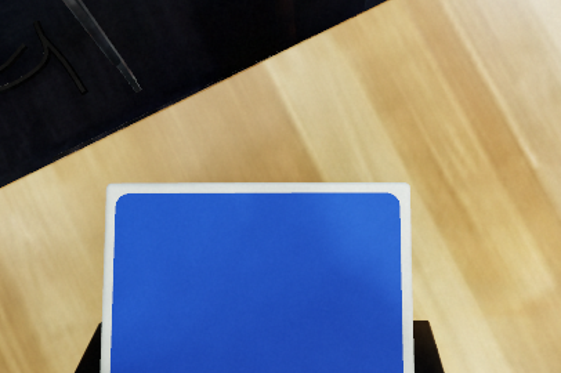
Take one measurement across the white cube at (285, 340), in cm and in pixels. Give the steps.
Physical size ≈ 7.0 cm
Edges: (101, 340), (413, 340)
Apparent size = 413 - 101 = 312 px
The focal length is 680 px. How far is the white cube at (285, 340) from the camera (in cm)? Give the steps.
Distance = focal length · physical size / apparent size = 680 · 7.0 / 312 = 15.3 cm
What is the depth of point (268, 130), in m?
0.23
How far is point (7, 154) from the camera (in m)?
0.97
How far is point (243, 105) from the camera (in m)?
0.23
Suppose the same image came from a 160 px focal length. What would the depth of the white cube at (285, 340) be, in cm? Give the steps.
Distance = focal length · physical size / apparent size = 160 · 7.0 / 312 = 3.6 cm
